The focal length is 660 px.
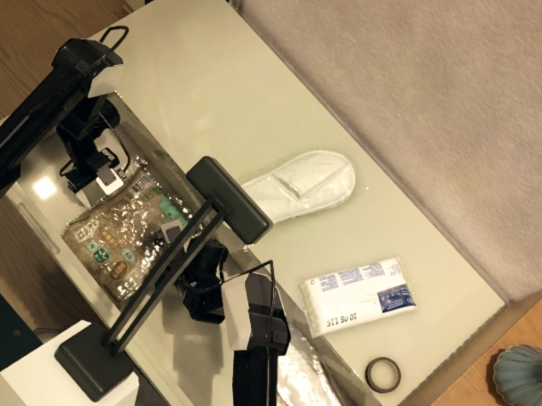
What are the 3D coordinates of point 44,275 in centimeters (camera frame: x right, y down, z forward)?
(-60.9, 19.4, 175.9)

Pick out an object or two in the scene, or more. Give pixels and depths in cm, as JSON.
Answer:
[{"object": "white slipper", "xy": [307, 193], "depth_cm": 124.4}, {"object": "ribbed vase", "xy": [525, 366], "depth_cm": 99.4}, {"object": "black tape roll", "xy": [396, 369], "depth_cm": 117.7}]

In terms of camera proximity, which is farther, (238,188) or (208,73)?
(208,73)

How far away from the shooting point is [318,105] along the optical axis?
1363 mm

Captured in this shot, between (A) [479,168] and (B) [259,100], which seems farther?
(B) [259,100]

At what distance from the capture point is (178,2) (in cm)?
140.0

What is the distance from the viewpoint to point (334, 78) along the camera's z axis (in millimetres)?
1303

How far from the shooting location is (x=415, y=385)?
118.9 centimetres

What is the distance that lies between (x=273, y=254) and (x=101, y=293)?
328mm

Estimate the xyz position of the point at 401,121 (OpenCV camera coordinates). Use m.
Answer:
(0.240, -0.150, 1.212)

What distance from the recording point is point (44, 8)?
6.713 ft

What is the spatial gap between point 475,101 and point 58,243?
31.00 inches

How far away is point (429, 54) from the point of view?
3.427ft

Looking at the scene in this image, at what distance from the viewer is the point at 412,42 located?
1.06 meters

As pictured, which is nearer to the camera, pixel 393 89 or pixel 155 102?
pixel 393 89

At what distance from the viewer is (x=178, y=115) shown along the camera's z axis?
1306 millimetres

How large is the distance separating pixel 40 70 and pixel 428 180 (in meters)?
1.27

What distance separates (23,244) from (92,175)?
0.56 m
